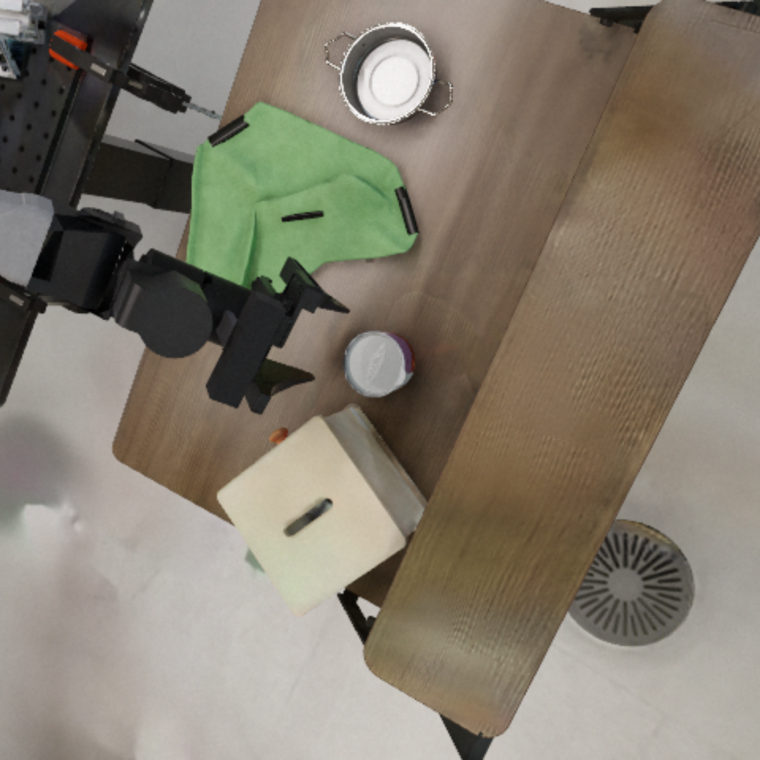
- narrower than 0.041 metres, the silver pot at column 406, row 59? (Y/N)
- N
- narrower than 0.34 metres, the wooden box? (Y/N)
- Y
